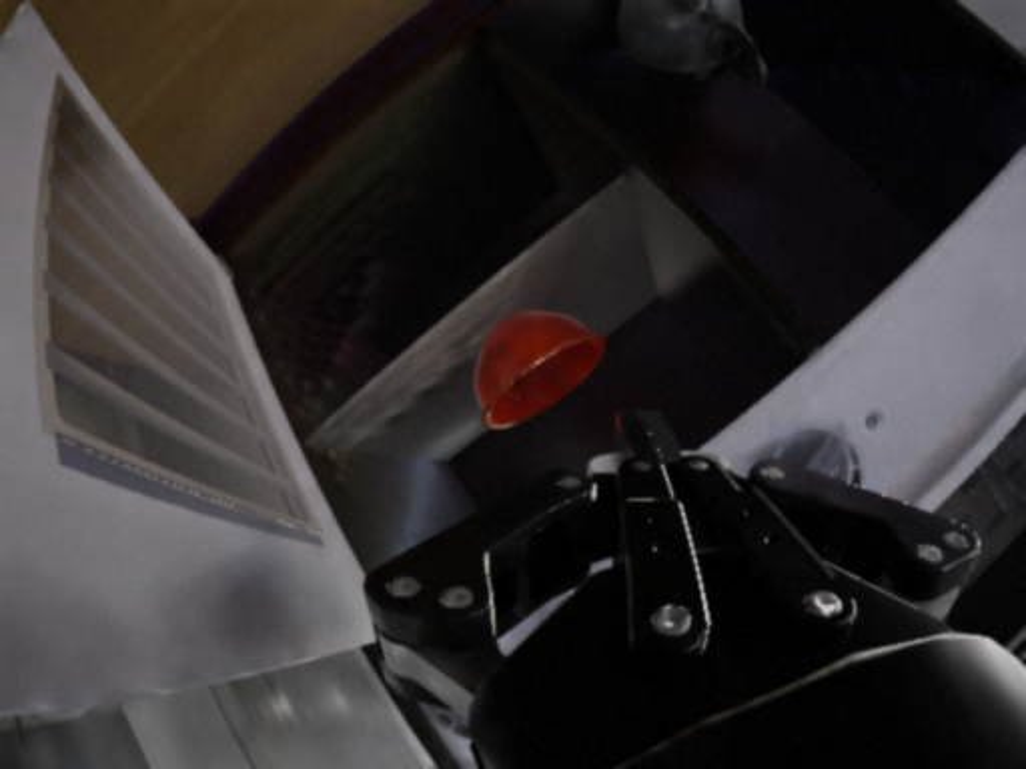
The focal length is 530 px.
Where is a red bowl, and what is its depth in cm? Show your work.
Position in the image: (538, 353)
Edges: (479, 401), (579, 321)
Apparent span = sqrt((579 - 479)^2 + (401 - 321)^2) = 128 px
True span ≈ 9.0 cm
Distance = focal length * true span / apparent span = 530 * 9.0 / 128 = 37.3 cm
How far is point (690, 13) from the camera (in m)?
0.337
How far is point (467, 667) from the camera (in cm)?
7.7
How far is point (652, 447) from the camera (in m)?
0.138
